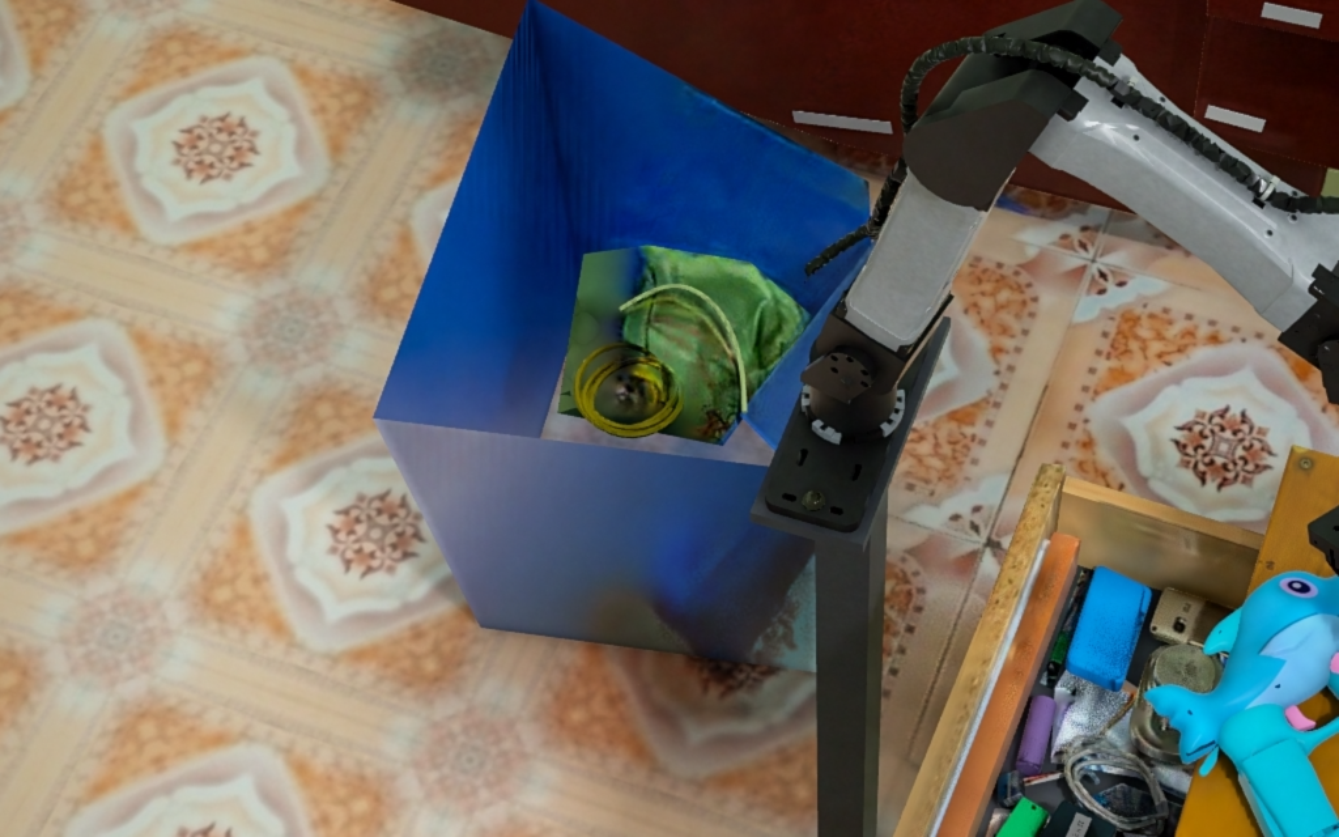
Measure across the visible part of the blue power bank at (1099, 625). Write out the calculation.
True size ≈ 4.4 cm
Edges: (1078, 619), (1137, 638)
Apparent size = √((1137 − 1078)² + (638 − 619)²) = 62 px
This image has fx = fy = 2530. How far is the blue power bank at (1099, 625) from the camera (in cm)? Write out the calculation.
Depth = focal length × true size / apparent size = 2530 × 4.4 / 62 = 179.5 cm
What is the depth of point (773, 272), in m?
2.532
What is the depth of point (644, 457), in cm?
219.2
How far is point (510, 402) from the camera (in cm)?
259.0
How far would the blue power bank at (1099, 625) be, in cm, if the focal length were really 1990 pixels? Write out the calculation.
Depth = focal length × true size / apparent size = 1990 × 4.4 / 62 = 141.2 cm
